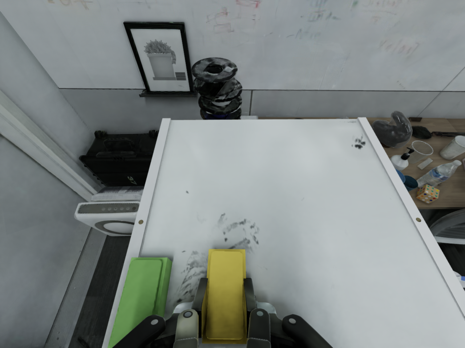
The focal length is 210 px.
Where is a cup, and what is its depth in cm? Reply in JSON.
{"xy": [456, 150], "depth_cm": 107.3}
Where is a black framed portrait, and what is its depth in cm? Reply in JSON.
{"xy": [156, 59], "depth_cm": 100.5}
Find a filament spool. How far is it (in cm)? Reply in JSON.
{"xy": [205, 82], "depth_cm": 92.0}
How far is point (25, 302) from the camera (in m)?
1.110
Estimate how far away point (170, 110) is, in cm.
128.9
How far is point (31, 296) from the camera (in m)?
1.139
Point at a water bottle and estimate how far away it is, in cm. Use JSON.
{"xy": [431, 180], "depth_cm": 97.1}
